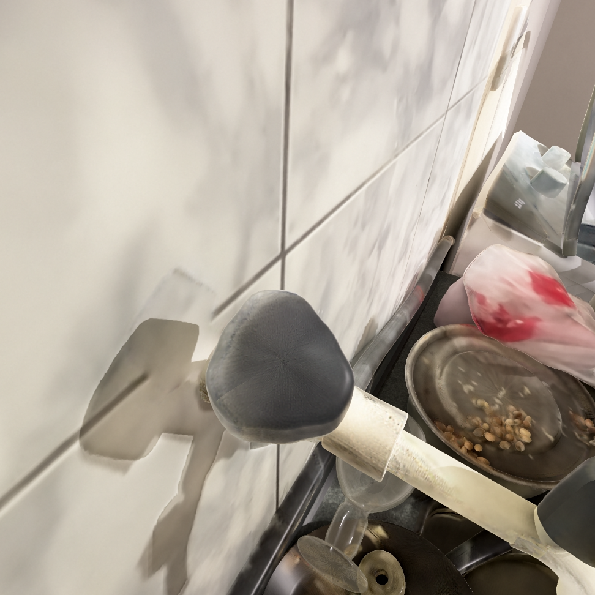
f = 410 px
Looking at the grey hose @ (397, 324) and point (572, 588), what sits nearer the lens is point (572, 588).
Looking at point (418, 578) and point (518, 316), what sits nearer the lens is point (418, 578).
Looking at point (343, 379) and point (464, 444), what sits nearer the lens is point (343, 379).
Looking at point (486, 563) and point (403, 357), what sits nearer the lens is point (486, 563).
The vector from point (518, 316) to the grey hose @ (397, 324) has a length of one hundred forty-eight millimetres.
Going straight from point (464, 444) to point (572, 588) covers two hundred ninety-five millimetres.
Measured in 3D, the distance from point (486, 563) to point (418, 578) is sixty-nine millimetres.
